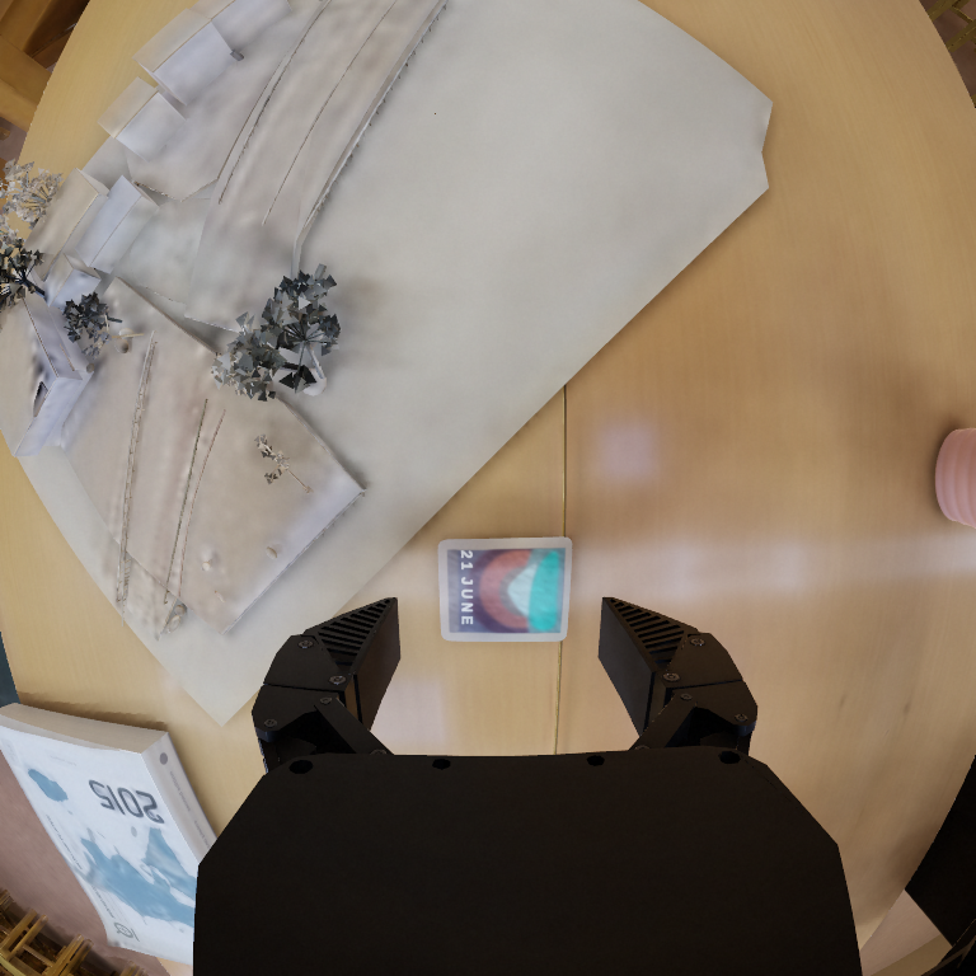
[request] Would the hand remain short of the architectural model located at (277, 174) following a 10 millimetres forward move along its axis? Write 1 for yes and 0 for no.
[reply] 1
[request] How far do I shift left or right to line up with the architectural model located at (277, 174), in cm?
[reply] 11.5 centimetres left
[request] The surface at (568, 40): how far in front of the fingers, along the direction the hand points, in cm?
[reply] Approximately 2.9 centimetres
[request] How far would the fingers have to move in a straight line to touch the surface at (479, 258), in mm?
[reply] Approximately 166 millimetres
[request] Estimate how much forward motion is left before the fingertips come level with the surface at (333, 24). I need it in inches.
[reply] Approximately 0.9 inches
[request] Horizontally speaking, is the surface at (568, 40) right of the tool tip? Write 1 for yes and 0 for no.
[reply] 1
